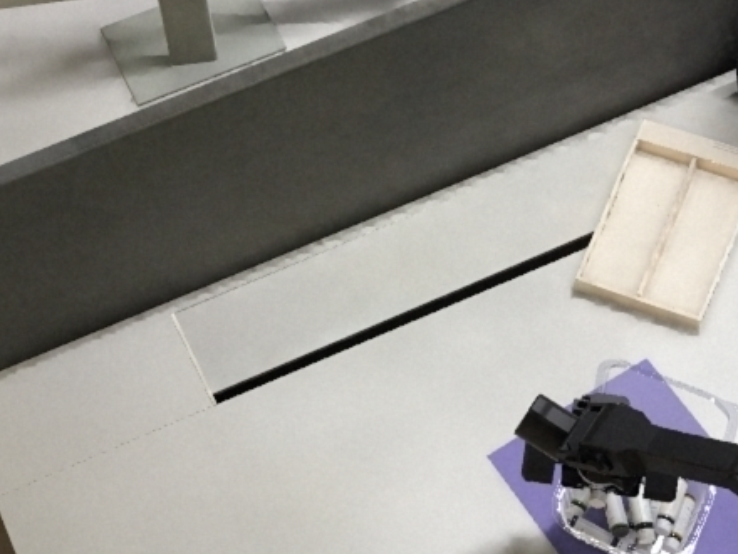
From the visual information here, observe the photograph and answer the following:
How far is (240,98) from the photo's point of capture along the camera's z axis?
2351 mm

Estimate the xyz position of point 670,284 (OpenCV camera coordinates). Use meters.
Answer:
(0.412, 0.010, 2.628)

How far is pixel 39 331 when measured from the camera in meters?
2.571

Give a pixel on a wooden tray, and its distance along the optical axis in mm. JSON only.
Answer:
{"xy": [658, 224], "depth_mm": 2678}

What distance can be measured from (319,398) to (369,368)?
0.264 ft

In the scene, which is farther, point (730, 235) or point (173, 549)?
point (730, 235)

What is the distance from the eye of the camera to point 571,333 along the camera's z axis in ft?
8.523

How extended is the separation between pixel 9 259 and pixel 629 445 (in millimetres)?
822

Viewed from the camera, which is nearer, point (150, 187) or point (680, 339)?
point (150, 187)

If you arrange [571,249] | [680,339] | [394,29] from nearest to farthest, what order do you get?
[394,29] < [680,339] < [571,249]

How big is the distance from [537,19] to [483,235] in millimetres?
340

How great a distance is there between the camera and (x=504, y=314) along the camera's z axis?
261.7cm

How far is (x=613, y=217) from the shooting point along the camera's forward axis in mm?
2687

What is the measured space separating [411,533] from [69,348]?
21.30 inches

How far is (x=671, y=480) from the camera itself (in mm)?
2291

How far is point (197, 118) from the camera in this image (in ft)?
7.696

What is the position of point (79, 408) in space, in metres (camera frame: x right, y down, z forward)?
(-0.387, 0.176, 2.571)

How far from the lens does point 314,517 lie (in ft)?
8.120
